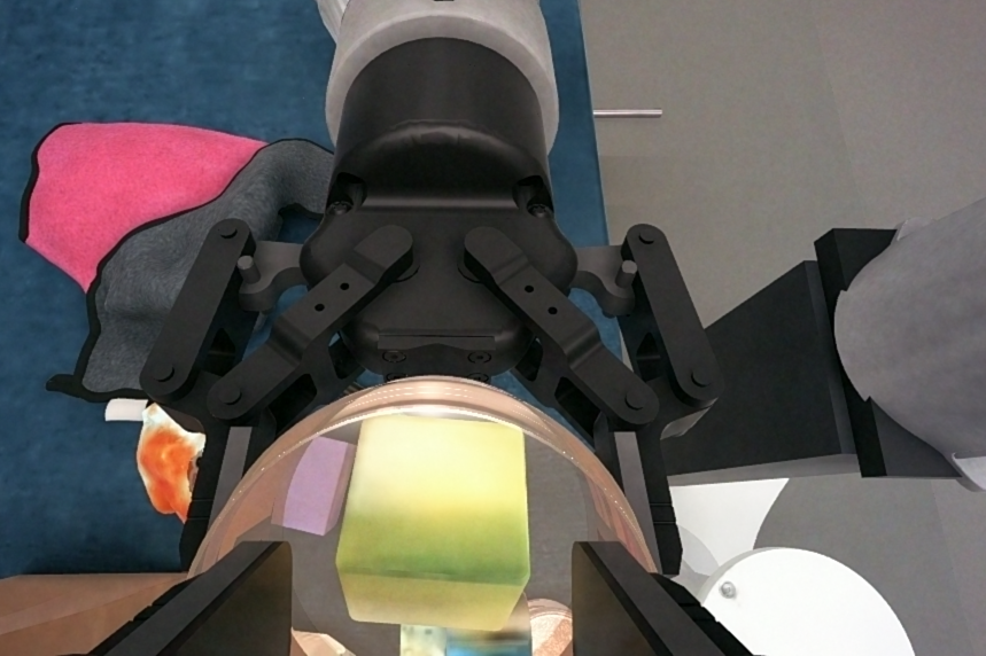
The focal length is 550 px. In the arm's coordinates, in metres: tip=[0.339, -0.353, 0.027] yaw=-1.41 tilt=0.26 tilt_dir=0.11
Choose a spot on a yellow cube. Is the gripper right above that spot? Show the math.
Yellow cube: at (417, 549)
Where the gripper would land: (434, 593)
Error right in the picture ≈ -0.004 m
Error up in the picture ≈ 0.009 m
Picture right, in the arm's axes = (cos(yaw), sin(yaw)) = (cos(-1.41), sin(-1.41)) = (0.160, -0.987)
Picture up, in the arm's axes = (-sin(yaw), cos(yaw)) = (0.987, 0.160)
Move = error right * picture right + error up * picture up = -0.004 * (0.160, -0.987) + 0.009 * (0.987, 0.160) = (0.008, 0.005) m
Target = tip + move = (0.339, -0.353) + (0.008, 0.005) = (0.347, -0.348) m
Length of the move = sqrt(0.008^2 + 0.005^2) = 0.009 m
Lined up (within 0.02 m)? 0.009 < 0.02, so yes
